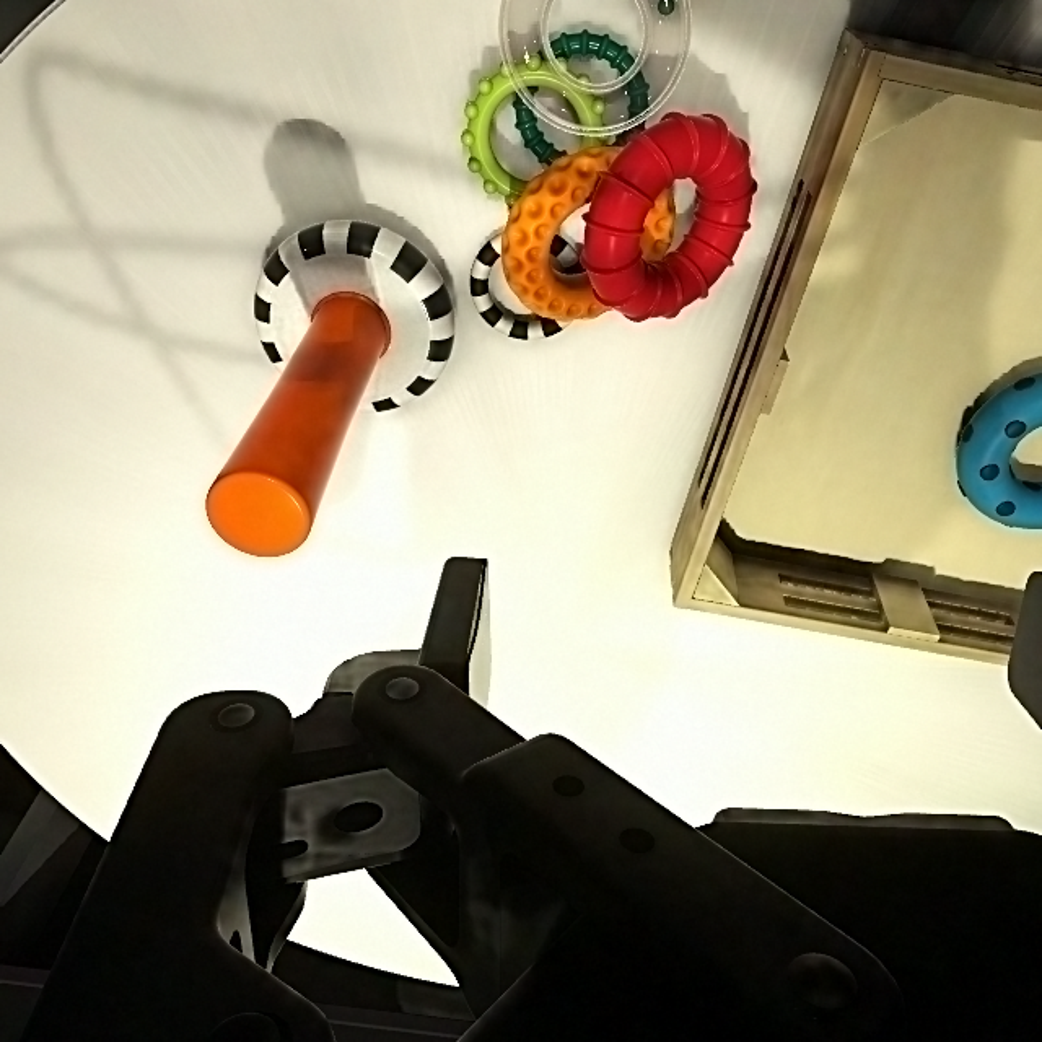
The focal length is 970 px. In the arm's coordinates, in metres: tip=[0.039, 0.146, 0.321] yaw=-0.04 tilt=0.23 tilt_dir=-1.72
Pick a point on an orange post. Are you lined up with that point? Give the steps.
Orange post: at (378, 293)
Spot straight below the gripper: (663, 133)
Offset right in the picture ≈ -0.136 m
Offset up in the picture ≈ -0.085 m
Picture right, in the arm's axes = (cos(yaw), sin(yaw)) = (cos(-0.04), sin(-0.04)) = (0.999, -0.040)
Picture up, in the arm's axes = (-sin(yaw), cos(yaw)) = (0.040, 0.999)
Move = offset right × picture right + offset up × picture up = -0.136 × (0.999, -0.040) + (-0.085) × (0.040, 0.999) = (-0.139, -0.079) m
New position = tip + move = (0.039, 0.146) + (-0.139, -0.079) = (-0.100, 0.067) m
Distance to move = √((-0.139)² + (-0.079)²) = 0.160 m
Lined up (within 0.02 m)? 0.160 ≥ 0.02, so no
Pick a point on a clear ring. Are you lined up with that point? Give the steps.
Clear ring: at (661, 49)
Spot straight below the gripper: (663, 133)
Offset right in the picture ≈ -0.002 m
Offset up in the picture ≈ 0.029 m
Picture right, in the arm's axes = (cos(yaw), sin(yaw)) = (cos(-0.04), sin(-0.04)) = (0.999, -0.040)
Picture up, in the arm's axes = (-sin(yaw), cos(yaw)) = (0.040, 0.999)
Move = offset right × picture right + offset up × picture up = -0.002 × (0.999, -0.040) + 0.029 × (0.040, 0.999) = (-0.001, 0.029) m
New position = tip + move = (0.039, 0.146) + (-0.001, 0.029) = (0.038, 0.175) m
Distance to move = √((-0.001)² + 0.029²) = 0.029 m
Lined up (within 0.02 m)? 0.029 ≥ 0.02, so no
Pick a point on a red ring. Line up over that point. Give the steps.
Red ring: at (635, 175)
Spot straight below the gripper: (663, 133)
Offset right in the picture ≈ -0.011 m
Offset up in the picture ≈ -0.013 m
Picture right, in the arm's axes = (cos(yaw), sin(yaw)) = (cos(-0.04), sin(-0.04)) = (0.999, -0.040)
Picture up, in the arm's axes = (-sin(yaw), cos(yaw)) = (0.040, 0.999)
Move = offset right × picture right + offset up × picture up = -0.011 × (0.999, -0.040) + (-0.013) × (0.040, 0.999) = (-0.012, -0.013) m
New position = tip + move = (0.039, 0.146) + (-0.012, -0.013) = (0.027, 0.133) m
Distance to move = √((-0.012)² + (-0.013)²) = 0.018 m
Lined up to begin with (within 0.02 m)? 0.018 < 0.02, so yes
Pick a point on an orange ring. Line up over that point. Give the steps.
Orange ring: at (580, 171)
Spot straight below the gripper: (663, 133)
Offset right in the picture ≈ -0.035 m
Offset up in the picture ≈ -0.018 m
Picture right, in the arm's axes = (cos(yaw), sin(yaw)) = (cos(-0.04), sin(-0.04)) = (0.999, -0.040)
Picture up, in the arm's axes = (-sin(yaw), cos(yaw)) = (0.040, 0.999)
Move = offset right × picture right + offset up × picture up = -0.035 × (0.999, -0.040) + (-0.018) × (0.040, 0.999) = (-0.036, -0.017) m
New position = tip + move = (0.039, 0.146) + (-0.036, -0.017) = (0.003, 0.129) m
Distance to move = √((-0.036)² + (-0.017)²) = 0.040 m
Lined up to begin with (within 0.02 m)? 0.040 ≥ 0.02, so no
